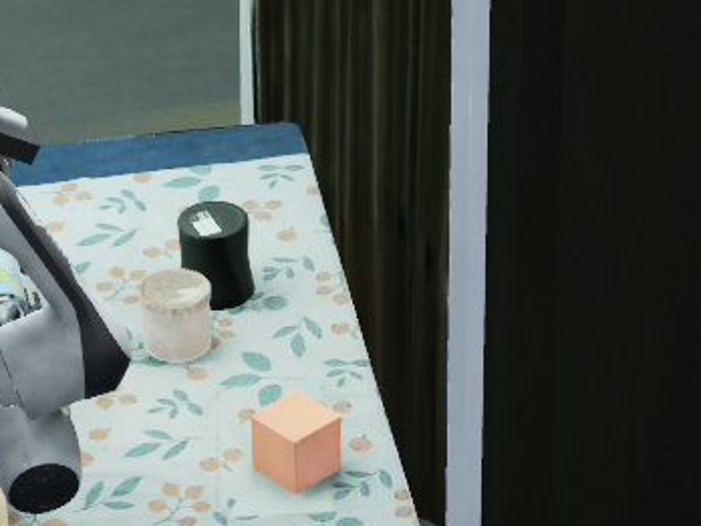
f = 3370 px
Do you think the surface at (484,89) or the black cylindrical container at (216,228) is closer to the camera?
surface at (484,89)
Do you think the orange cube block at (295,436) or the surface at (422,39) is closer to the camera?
orange cube block at (295,436)
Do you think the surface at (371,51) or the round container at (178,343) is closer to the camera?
round container at (178,343)
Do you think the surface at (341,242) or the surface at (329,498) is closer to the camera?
surface at (329,498)
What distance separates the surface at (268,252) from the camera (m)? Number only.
3.97
